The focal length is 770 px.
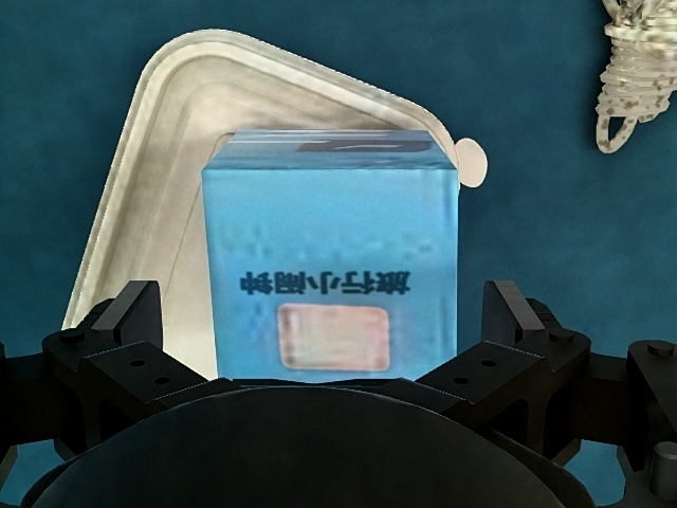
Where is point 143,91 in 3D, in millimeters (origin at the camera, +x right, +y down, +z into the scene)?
(-74, -62, 293)

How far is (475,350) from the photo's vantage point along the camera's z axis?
0.461ft

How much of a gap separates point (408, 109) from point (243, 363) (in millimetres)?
123

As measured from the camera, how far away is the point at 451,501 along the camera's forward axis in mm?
67

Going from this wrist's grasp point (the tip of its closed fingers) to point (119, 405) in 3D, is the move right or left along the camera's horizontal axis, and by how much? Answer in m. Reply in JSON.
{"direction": "left", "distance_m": 0.032}

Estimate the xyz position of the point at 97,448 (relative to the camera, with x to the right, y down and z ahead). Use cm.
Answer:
(-2.6, 2.1, 8.2)

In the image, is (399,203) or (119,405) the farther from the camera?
(399,203)

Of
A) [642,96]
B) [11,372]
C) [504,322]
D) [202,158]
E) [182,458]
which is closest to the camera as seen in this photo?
[182,458]

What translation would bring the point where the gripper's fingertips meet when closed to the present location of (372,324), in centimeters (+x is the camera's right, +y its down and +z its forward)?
(1.5, 0.6, 1.5)

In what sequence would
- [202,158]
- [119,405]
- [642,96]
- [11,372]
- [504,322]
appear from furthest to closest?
[642,96] > [202,158] > [504,322] > [11,372] > [119,405]

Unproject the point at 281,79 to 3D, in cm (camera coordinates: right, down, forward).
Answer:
(-2.1, -6.6, 29.1)

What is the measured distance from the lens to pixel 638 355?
0.495 feet

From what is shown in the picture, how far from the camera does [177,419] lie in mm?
79

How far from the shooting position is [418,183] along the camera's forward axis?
0.213m

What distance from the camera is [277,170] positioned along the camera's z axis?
0.697 feet

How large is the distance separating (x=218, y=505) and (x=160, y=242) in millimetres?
255

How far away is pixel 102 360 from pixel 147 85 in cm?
17.5

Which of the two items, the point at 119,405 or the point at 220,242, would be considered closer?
the point at 119,405

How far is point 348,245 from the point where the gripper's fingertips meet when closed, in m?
0.020

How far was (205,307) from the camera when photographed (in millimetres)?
313

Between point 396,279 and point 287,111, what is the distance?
0.103 meters

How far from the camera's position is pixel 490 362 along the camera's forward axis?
13.6 cm

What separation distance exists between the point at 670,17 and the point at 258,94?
167 millimetres

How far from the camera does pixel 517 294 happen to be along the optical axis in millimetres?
188

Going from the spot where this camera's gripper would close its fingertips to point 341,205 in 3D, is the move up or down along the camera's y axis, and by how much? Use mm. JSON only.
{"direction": "up", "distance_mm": 28}

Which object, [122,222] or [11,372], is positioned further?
[122,222]

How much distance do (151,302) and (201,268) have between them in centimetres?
11.5
